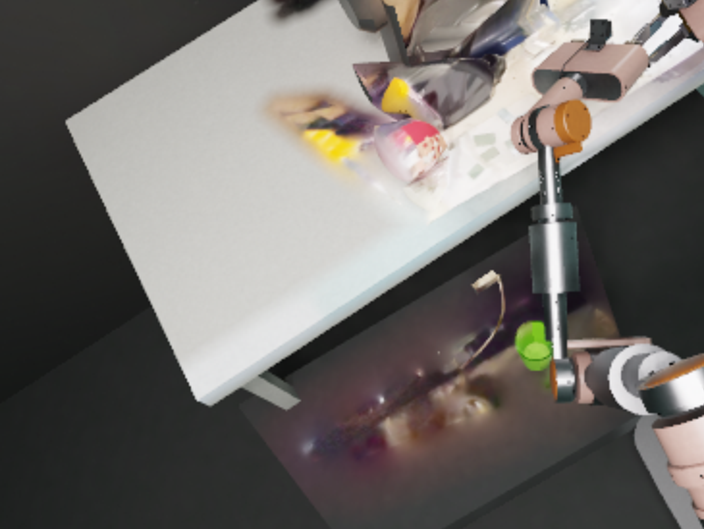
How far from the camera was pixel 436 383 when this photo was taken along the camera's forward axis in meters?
1.531

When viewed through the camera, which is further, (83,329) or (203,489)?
(83,329)

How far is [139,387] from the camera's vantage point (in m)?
2.022

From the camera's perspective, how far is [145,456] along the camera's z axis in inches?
76.08

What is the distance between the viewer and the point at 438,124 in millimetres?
1181

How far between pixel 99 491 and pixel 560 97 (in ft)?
5.432

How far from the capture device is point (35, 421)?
2.070m

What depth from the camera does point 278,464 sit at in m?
1.819

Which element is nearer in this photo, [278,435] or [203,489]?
[278,435]

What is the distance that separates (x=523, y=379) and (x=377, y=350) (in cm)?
35.0

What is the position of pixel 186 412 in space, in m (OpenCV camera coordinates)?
(-0.463, 0.418, 1.951)

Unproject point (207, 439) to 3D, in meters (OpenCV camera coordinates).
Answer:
(-0.395, 0.484, 1.902)

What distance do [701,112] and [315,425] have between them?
4.553ft

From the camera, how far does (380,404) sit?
5.080ft

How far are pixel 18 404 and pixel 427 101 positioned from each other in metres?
1.612

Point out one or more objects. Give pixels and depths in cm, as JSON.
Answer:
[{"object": "packet", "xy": [406, 157], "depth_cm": 114.3}]

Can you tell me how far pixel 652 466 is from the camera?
1541mm

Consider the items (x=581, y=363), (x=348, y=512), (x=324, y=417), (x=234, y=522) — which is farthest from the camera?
(x=234, y=522)
